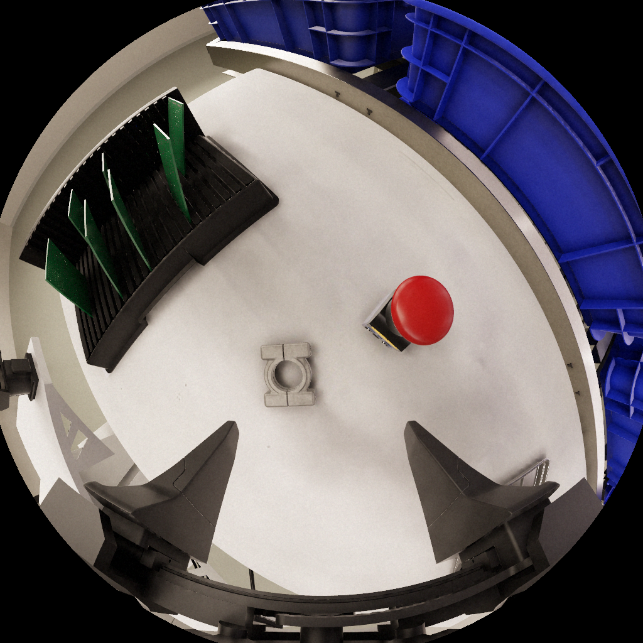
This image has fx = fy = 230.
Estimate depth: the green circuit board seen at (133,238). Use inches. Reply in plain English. Measured from the camera, the green circuit board seen at (133,238) is 4.7 in away.
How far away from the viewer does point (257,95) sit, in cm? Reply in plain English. Along the camera's viewing axis, point (257,95) is 21.1 cm out.
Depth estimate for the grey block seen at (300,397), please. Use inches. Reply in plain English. The distance from the camera to the grey block seen at (300,397) is 6.5 in.
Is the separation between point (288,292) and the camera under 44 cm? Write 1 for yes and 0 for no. 1
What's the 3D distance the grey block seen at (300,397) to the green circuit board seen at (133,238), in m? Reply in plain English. The direct distance between the grey block seen at (300,397) and the green circuit board seen at (133,238) works out to 0.171 m.
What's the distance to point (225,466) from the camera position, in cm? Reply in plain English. Measured from the camera, point (225,466) is 8.7 cm away.
